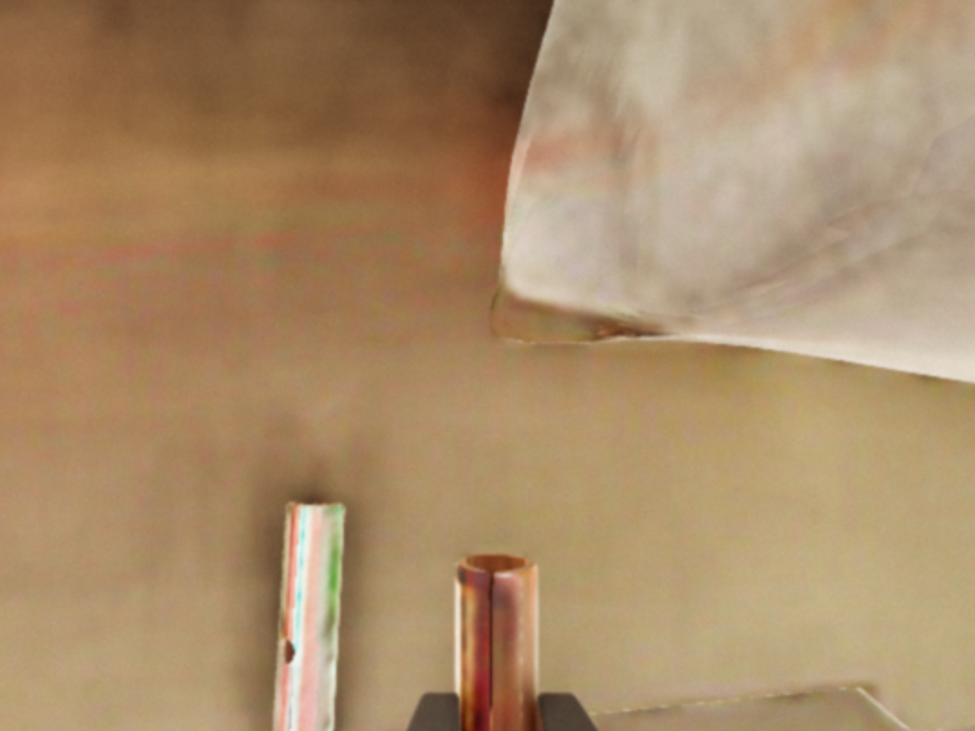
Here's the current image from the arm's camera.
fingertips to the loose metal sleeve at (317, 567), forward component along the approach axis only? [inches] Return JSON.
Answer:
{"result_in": 1.7}
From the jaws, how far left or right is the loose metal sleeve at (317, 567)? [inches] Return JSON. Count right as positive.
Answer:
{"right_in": -0.9}
